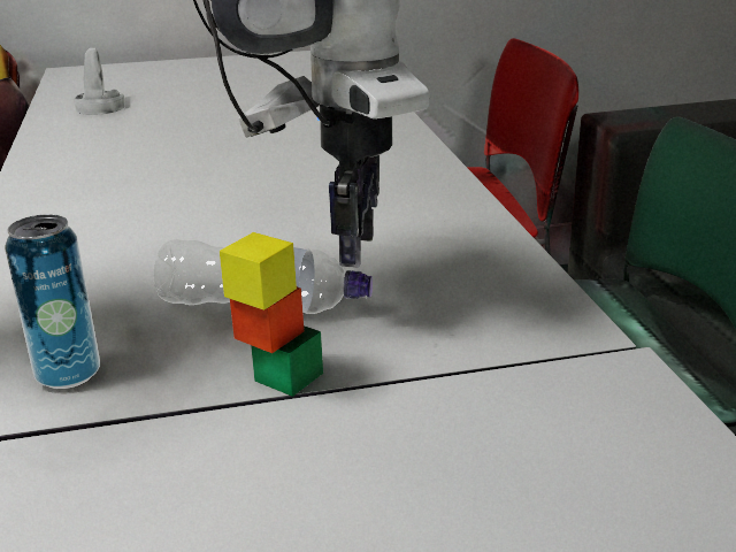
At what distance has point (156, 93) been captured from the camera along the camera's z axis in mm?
1882

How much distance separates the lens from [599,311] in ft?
3.293

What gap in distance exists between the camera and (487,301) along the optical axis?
102.9 cm

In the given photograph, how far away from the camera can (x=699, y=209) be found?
148.9 centimetres

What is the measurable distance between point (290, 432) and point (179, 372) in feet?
0.530

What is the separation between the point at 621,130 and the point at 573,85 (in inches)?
5.48

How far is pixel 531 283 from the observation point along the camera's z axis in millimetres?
1068

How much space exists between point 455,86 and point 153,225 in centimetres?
139.1

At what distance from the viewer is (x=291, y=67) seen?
6.783ft

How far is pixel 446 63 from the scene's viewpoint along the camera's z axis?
2.411m

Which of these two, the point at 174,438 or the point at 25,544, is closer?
the point at 25,544

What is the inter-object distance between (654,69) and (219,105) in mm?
1388

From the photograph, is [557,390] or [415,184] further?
[415,184]

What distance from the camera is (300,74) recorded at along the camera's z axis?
6.585ft

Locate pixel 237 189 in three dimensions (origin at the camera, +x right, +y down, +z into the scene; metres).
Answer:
(-0.202, -0.134, 1.370)

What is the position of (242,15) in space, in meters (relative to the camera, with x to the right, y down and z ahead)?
(-0.114, -0.236, 0.801)

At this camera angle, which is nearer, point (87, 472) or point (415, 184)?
point (87, 472)
